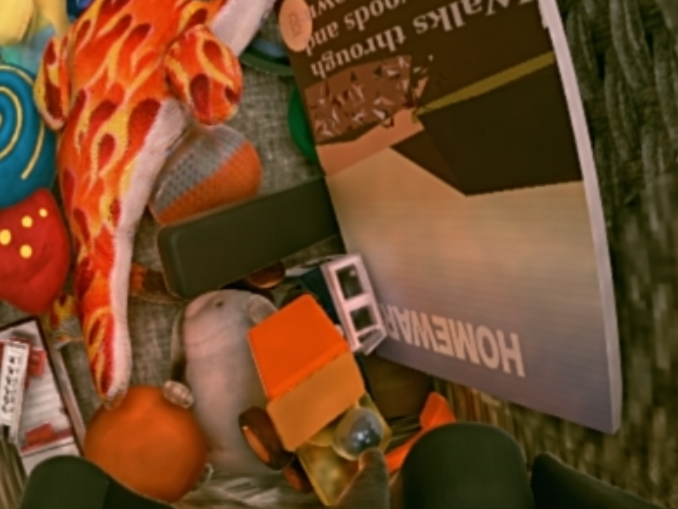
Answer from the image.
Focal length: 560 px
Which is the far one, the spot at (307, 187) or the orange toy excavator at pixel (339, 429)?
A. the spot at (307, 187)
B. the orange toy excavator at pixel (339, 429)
A
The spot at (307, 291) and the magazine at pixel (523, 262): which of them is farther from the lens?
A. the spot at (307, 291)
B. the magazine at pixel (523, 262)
A
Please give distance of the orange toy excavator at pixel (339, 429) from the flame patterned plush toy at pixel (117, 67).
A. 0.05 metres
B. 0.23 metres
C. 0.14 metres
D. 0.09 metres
B
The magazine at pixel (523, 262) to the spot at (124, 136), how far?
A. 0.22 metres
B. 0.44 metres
A
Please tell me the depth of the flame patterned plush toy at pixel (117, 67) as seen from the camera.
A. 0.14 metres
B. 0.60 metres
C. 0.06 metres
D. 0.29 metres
D
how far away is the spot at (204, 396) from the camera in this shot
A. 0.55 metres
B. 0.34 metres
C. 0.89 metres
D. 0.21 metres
B
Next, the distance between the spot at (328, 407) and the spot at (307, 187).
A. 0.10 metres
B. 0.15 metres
B
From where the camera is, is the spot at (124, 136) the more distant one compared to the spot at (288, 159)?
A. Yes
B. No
B
